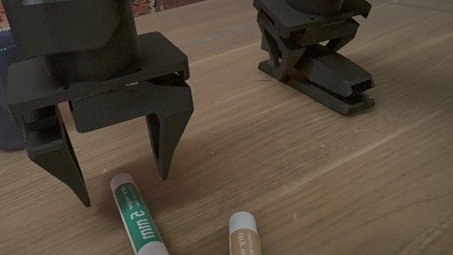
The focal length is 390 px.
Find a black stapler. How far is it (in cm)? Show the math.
Location: (325, 80)
Endpoints: (322, 104), (347, 58)
Apparent span = √((347 − 322)² + (104 − 58)²) = 52 px
Real span ≈ 5.2 cm
Depth = focal length × real span / apparent span = 390 × 5.2 / 52 = 39.0 cm
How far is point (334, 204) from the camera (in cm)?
26.9
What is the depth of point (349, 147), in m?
0.326
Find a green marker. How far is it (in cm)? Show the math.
Location: (140, 239)
Endpoints: (124, 227), (150, 215)
Apparent span = √((150 − 124)² + (227 − 215)²) = 29 px
Real span ≈ 1.8 cm
Depth = focal length × real span / apparent span = 390 × 1.8 / 29 = 24.2 cm
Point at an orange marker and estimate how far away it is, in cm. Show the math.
Location: (240, 229)
Endpoints: (229, 238), (258, 235)
Apparent span = √((258 − 229)² + (238 − 235)²) = 29 px
Real span ≈ 1.7 cm
Depth = focal length × real span / apparent span = 390 × 1.7 / 29 = 22.9 cm
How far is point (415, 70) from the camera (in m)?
0.445
